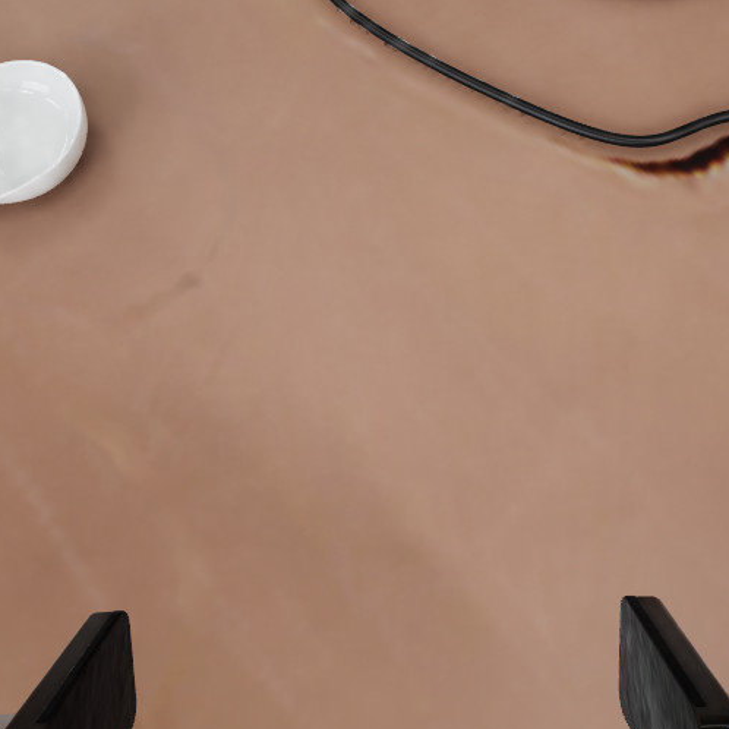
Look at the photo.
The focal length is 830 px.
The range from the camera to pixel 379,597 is 29.8 centimetres.
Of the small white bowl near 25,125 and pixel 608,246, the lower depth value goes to pixel 608,246.
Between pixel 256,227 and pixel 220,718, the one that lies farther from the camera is pixel 256,227.
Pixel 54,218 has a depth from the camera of 36.7 centimetres.
